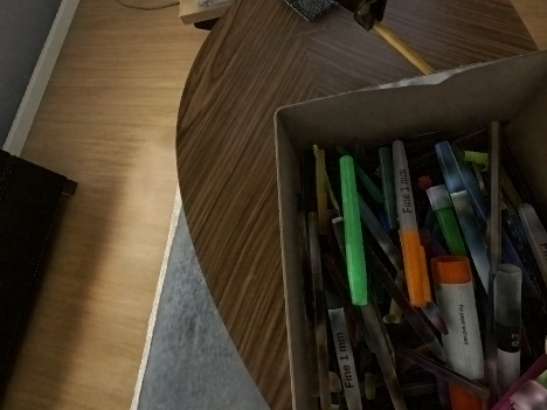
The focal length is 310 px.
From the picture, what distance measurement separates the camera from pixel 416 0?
35.2 cm

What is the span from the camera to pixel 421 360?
0.227 meters

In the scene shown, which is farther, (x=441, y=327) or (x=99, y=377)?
(x=99, y=377)

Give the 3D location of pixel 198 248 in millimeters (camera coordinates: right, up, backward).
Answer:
(-80, -45, -329)

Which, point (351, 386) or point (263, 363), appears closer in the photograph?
point (351, 386)

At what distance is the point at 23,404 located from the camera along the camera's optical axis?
1.332 m

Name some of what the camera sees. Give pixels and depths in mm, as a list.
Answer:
- yellow pencil (410,57): 288 mm

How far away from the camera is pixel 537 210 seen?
24.7 cm

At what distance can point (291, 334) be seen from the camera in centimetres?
18.7

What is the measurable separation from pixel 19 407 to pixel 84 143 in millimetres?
1224

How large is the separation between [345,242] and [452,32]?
27.7 cm

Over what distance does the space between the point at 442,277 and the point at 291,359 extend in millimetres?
119

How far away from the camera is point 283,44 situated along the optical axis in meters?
0.376

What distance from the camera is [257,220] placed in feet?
1.059

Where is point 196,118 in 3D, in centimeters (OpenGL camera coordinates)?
(-9.3, 10.6, -37.5)

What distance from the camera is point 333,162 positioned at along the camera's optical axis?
26.4 cm

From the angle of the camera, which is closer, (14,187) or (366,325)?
(366,325)

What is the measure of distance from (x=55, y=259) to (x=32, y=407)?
609 millimetres
